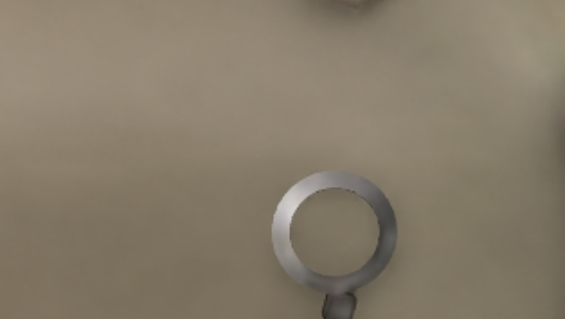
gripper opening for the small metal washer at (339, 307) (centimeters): 1.6
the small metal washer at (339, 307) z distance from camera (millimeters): 146
